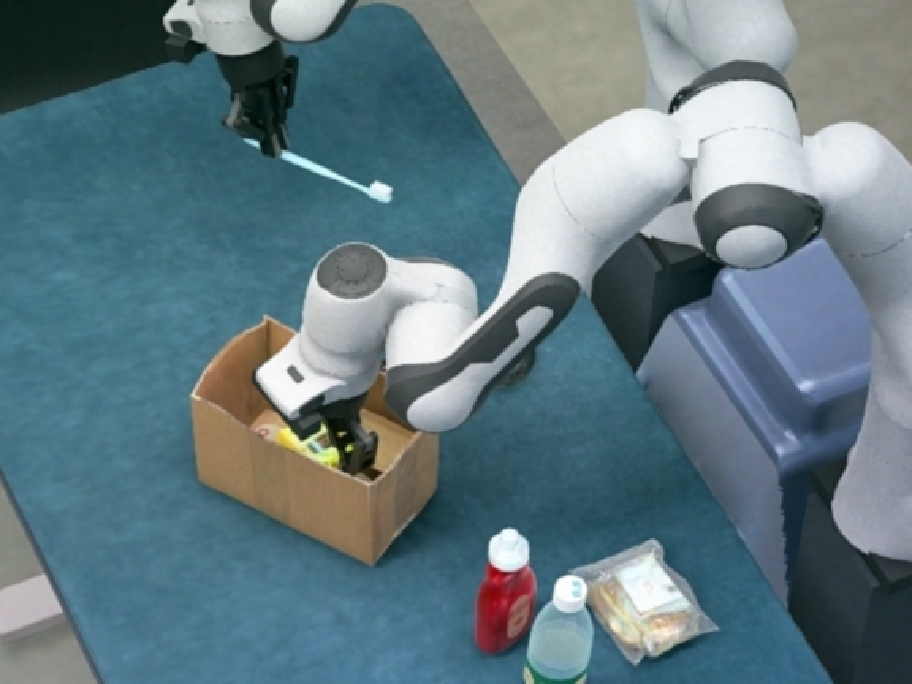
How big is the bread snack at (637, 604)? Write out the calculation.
Physical size ≈ 9.8 cm
Endpoints: (603, 628), (679, 576)
Apparent size = sqrt((679 - 603)^2 + (628 - 576)^2) = 92 px
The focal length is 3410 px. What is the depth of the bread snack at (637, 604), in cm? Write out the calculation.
Distance = focal length * physical size / apparent size = 3410 * 9.8 / 92 = 363.2 cm
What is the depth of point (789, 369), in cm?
385.6
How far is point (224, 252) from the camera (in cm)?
400.3
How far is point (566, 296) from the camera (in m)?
3.332
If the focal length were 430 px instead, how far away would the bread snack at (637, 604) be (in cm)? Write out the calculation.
Distance = focal length * physical size / apparent size = 430 * 9.8 / 92 = 45.8 cm
